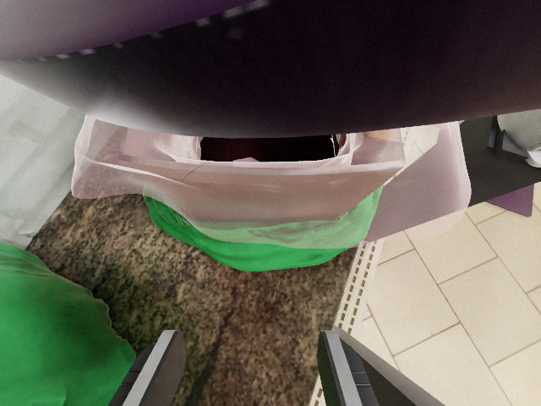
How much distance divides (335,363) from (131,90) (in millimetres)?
124

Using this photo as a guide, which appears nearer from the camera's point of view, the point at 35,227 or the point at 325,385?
the point at 325,385

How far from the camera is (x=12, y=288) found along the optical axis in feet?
0.725

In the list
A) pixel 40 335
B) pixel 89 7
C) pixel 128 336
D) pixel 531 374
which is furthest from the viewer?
pixel 531 374

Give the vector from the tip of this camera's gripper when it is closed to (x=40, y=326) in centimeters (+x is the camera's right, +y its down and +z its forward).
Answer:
(-20.8, 5.1, 10.8)

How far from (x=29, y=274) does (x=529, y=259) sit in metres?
2.027

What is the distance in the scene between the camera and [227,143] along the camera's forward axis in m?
0.358

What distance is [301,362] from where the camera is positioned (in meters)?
0.314

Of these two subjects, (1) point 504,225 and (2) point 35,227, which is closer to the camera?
(2) point 35,227

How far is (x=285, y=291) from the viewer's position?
345mm

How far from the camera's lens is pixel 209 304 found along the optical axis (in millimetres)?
340

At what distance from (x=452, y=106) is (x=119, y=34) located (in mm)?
92

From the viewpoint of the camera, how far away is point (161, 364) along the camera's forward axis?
8.0 centimetres

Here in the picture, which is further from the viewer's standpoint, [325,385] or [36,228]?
[36,228]

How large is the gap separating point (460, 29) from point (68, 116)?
492 millimetres

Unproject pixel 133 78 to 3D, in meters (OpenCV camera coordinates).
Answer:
(-0.044, -0.040, 0.070)

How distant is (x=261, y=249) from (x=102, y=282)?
0.868 ft

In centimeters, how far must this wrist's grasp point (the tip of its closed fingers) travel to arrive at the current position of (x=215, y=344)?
27.6

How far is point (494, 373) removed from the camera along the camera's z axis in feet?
3.502

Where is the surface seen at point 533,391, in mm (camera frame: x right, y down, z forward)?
(1258, 898, 1042)

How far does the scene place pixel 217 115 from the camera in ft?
0.271

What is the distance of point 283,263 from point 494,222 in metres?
1.643

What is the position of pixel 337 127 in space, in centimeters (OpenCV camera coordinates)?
(2.4, -2.7, 7.8)

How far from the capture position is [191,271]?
1.166 ft

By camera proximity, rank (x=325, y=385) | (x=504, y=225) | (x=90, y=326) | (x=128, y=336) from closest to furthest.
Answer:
(x=325, y=385)
(x=90, y=326)
(x=128, y=336)
(x=504, y=225)

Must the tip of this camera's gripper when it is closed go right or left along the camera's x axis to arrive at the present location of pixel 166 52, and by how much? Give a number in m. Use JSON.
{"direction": "left", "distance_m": 0.018}

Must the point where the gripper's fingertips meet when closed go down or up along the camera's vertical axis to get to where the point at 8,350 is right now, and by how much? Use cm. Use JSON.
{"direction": "down", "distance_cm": 5.5}
